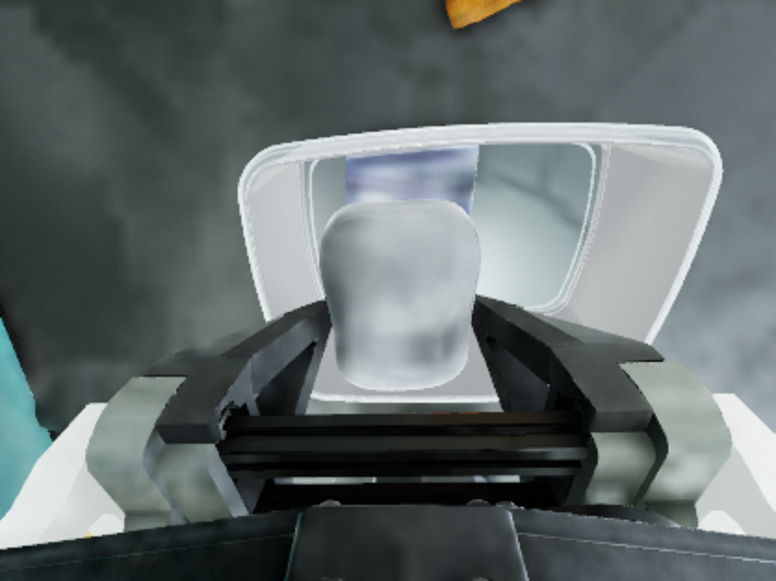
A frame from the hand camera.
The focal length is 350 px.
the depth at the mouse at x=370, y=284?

~12.1cm

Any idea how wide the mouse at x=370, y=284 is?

~5.6cm

